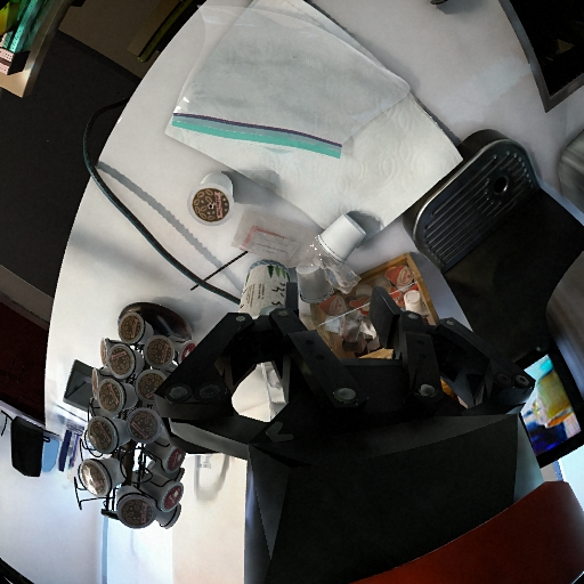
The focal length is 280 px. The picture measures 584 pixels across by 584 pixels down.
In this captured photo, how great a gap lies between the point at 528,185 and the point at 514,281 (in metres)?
0.130

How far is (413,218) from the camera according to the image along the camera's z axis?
0.300m

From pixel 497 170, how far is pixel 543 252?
0.368ft

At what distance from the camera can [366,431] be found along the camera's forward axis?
0.069 metres

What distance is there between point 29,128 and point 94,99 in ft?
1.422

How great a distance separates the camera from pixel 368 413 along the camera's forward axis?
0.074 metres

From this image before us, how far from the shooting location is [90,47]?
1.951 ft

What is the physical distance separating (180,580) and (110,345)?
1009mm

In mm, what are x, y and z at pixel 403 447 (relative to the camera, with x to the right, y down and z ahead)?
(26, 36, 54)

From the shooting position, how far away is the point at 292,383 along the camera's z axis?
10.3 cm

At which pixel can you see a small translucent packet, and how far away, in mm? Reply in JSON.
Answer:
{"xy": [253, 234], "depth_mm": 339}

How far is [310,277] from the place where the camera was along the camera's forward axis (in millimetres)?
356

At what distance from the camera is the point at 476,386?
0.340ft

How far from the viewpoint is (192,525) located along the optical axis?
70.4 centimetres

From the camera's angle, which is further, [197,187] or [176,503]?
[176,503]

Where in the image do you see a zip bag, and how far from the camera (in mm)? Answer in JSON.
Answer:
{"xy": [249, 57], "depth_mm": 191}

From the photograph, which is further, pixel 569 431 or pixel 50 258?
pixel 50 258

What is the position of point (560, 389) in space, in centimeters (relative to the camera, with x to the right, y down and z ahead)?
(26.7, 9.7, 17.4)

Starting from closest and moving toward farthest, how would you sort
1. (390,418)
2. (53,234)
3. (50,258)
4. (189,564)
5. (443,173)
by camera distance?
(390,418), (443,173), (189,564), (53,234), (50,258)

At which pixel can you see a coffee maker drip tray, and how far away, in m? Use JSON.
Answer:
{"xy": [452, 228], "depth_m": 0.301}
